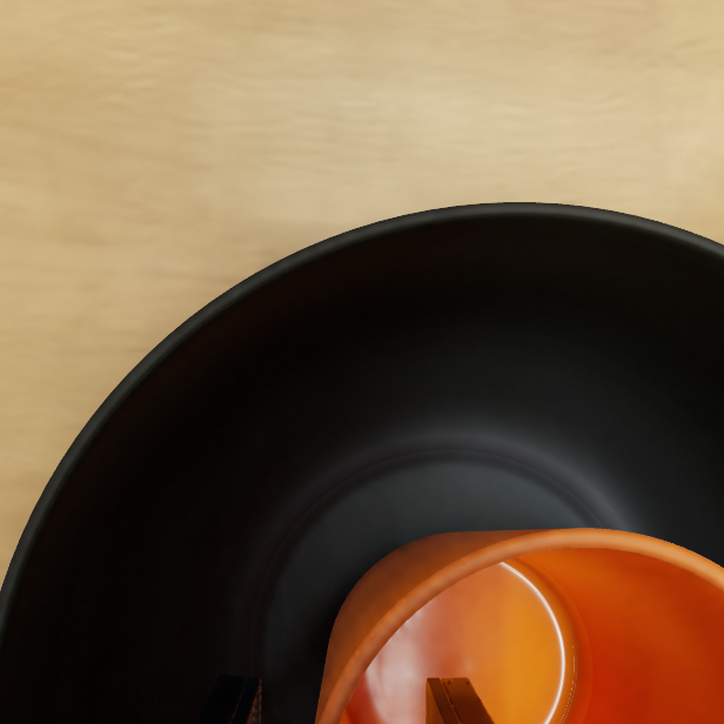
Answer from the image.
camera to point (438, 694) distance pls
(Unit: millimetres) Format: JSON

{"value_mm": 160}

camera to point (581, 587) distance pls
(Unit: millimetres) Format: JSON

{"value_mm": 211}

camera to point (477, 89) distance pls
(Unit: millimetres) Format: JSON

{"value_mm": 241}

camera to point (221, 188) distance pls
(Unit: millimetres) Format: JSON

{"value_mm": 233}

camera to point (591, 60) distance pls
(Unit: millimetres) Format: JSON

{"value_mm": 244}

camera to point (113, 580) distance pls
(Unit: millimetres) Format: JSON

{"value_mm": 200}

